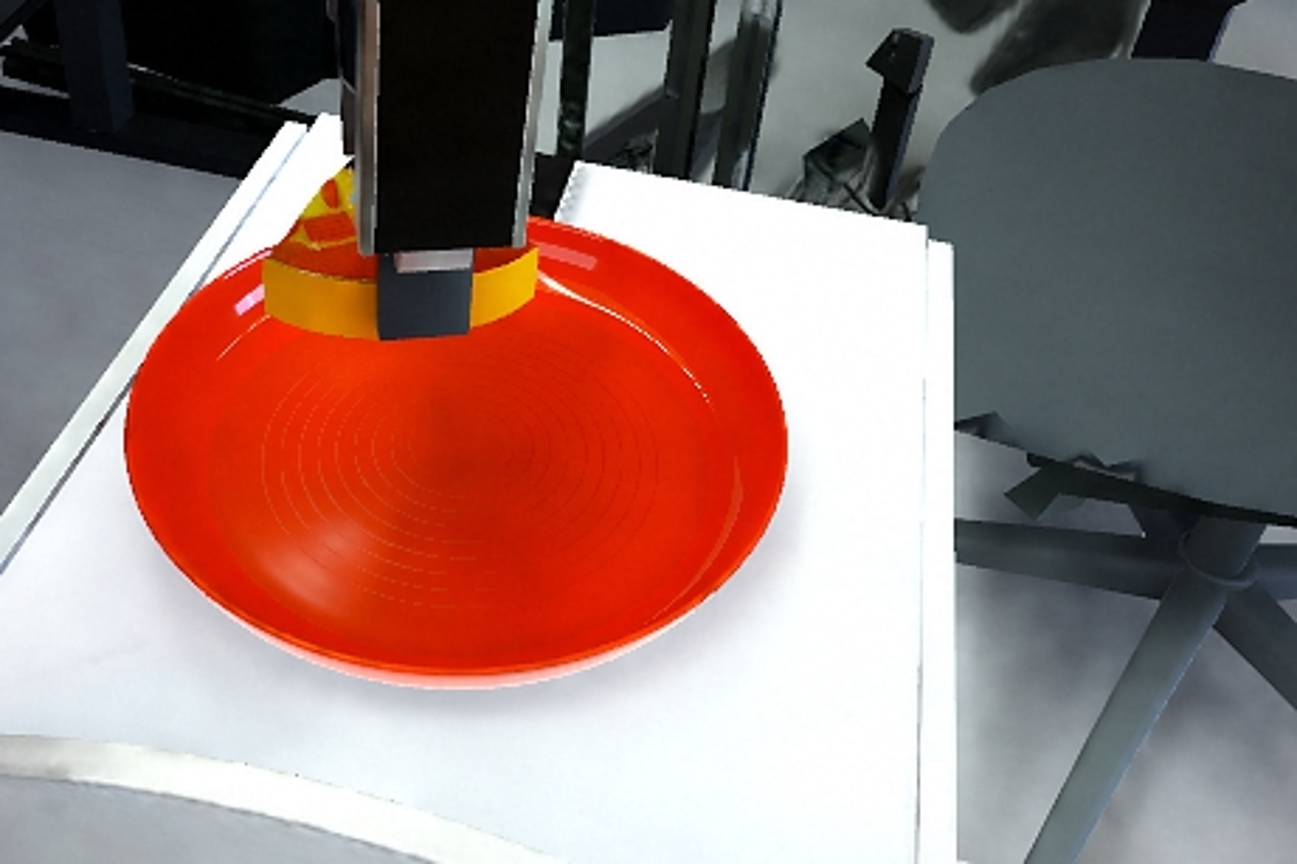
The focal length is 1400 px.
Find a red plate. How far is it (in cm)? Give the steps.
Position in the image: (350, 485)
Opposite edges: (132, 490), (787, 425)
Apparent size = sqrt((787 - 132)**2 + (490 - 425)**2) = 658 px
Real size ~ 18.3 cm
Depth = focal length * real size / apparent size = 1400 * 18.3 / 658 = 38.9 cm
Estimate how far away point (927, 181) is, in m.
1.23
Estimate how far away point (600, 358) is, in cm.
44.2
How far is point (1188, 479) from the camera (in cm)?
95.2
